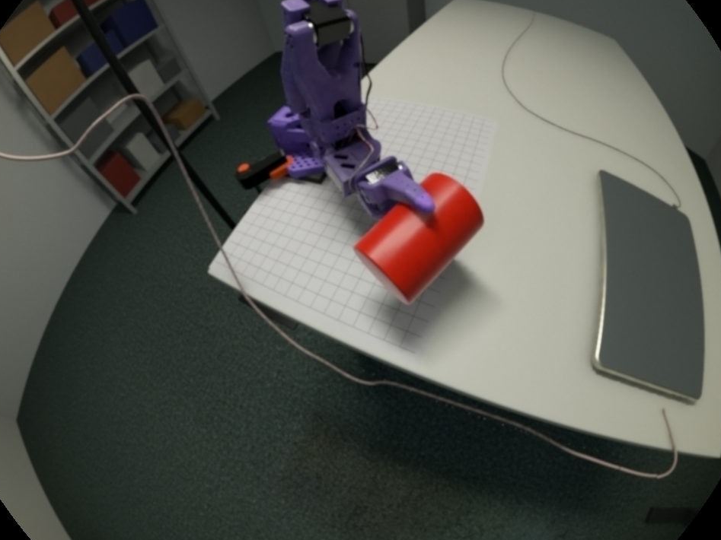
I need the actual distance from the red cylinder near (400, 247) to the clamp near (251, 179), not the on-screen one. (Unit: centimeters)

26.9

Of the spot at pixel (534, 441) and the laptop near (665, 268), which is a longer way from the camera?

spot at pixel (534, 441)

Estimate how far the laptop near (665, 268) lies from the spot at pixel (665, 226) in the physical scene. (Unit: centimeters)

8.4

Of the two, the spot at pixel (525, 162) and the red cylinder near (400, 247), which is closest to the camera?

red cylinder near (400, 247)

